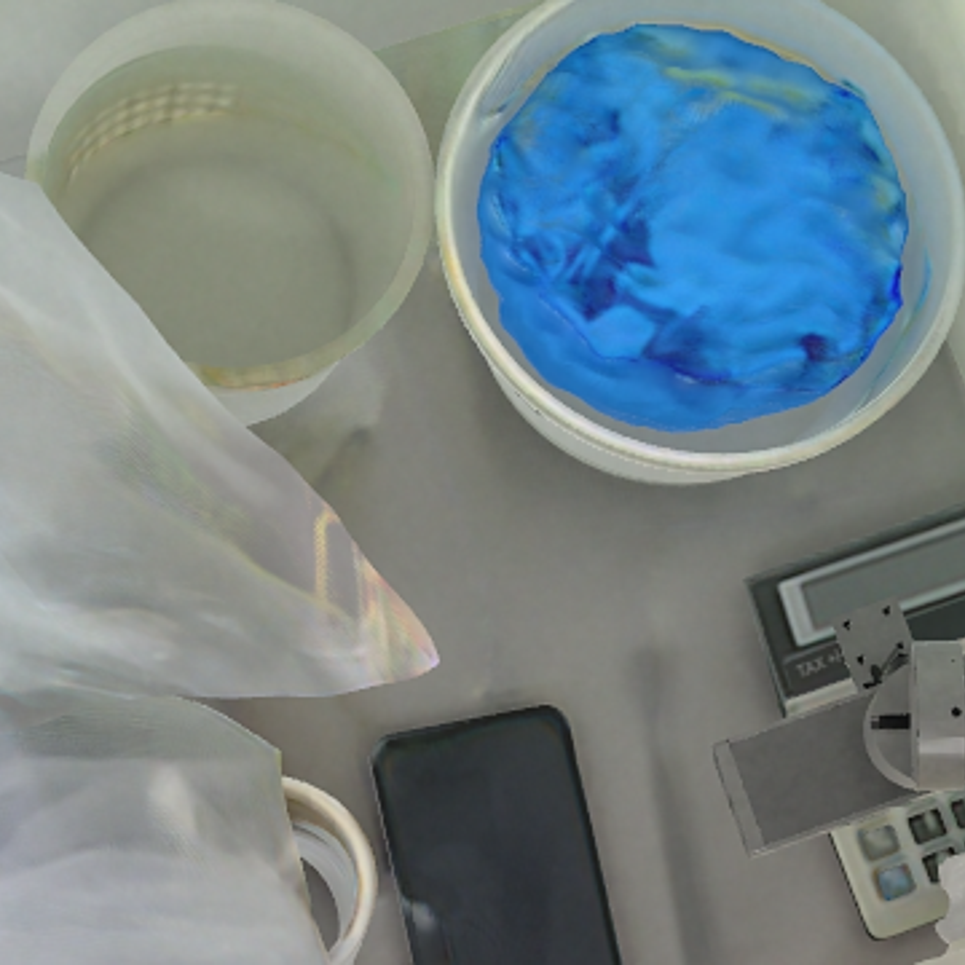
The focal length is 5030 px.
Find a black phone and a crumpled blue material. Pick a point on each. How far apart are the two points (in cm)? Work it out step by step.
Black phone: pixel (448, 805), depth ≈ 200.0 cm
Crumpled blue material: pixel (644, 293), depth ≈ 195.6 cm
Difference across the image ≈ 21.6 cm
Depth difference = 200.0 − 195.6 = 4.4 cm
Total distance = √(difference across the image² + depth difference²) = √(21.6² + 4.4²) = 22.0 cm
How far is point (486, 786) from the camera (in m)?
2.003
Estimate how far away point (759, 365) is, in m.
1.970
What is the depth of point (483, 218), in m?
1.971
